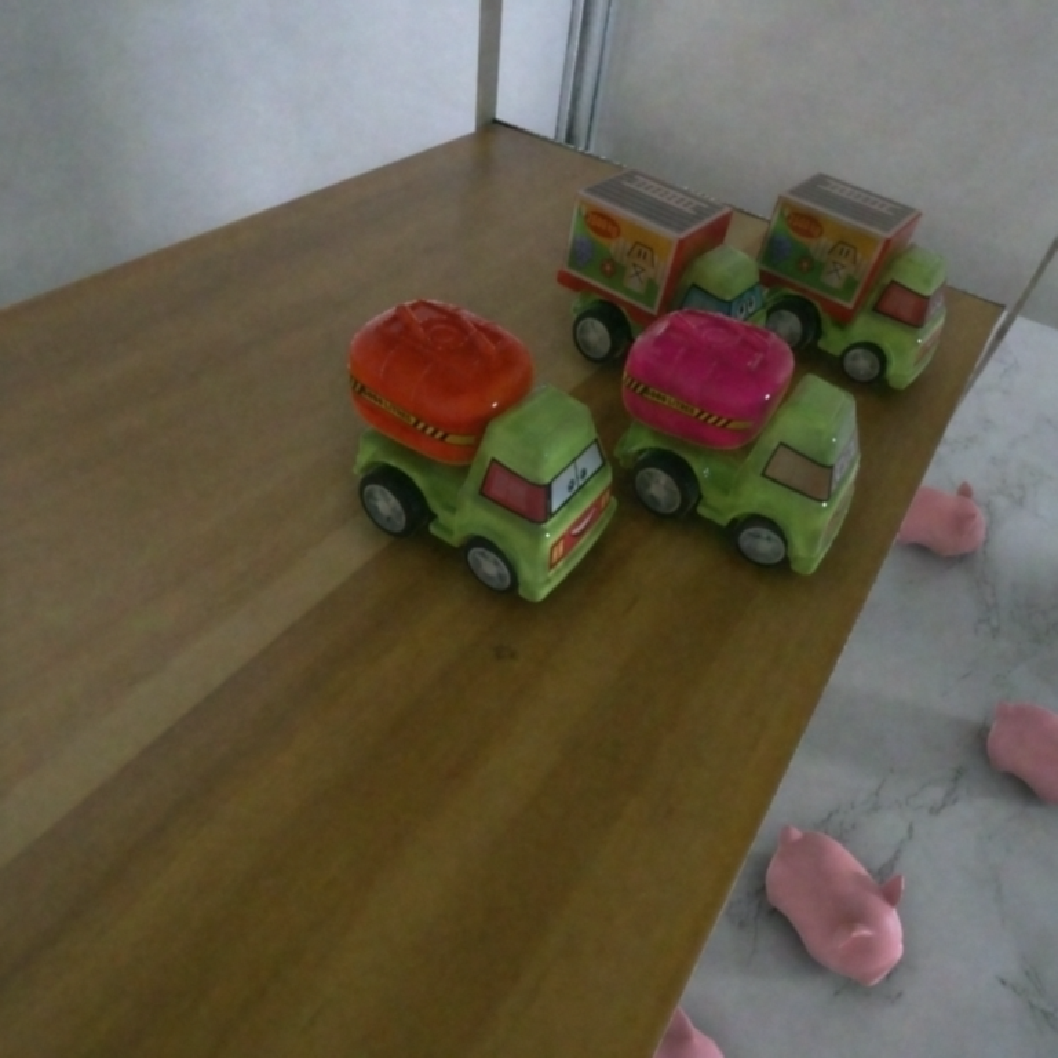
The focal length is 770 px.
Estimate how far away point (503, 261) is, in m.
0.225
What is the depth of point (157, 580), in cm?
13.1
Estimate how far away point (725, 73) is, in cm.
68.4
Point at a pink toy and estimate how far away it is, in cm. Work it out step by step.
Location: (936, 511)
Endpoints: (935, 489), (943, 554)
Apparent size = sqrt((943 - 935)**2 + (554 - 489)**2) = 65 px
True size ~ 3.4 cm
Distance = focal length * true size / apparent size = 770 * 3.4 / 65 = 40.3 cm
